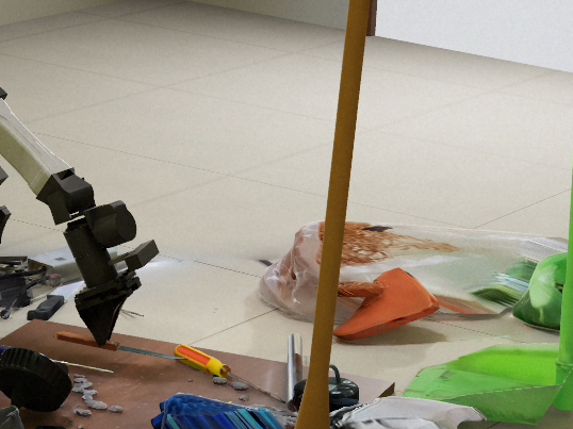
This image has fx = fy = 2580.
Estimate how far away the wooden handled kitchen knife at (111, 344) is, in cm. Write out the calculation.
Physical size ≈ 22.3 cm
Opposite edges: (54, 333), (180, 359)
Size in the image = √((180 - 54)² + (359 - 333)²) = 129 px
Depth = focal length · physical size / size in the image = 2580 · 22.3 / 129 = 446.0 cm
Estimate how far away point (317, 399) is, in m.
3.576
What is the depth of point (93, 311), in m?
4.363
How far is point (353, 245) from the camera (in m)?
4.855
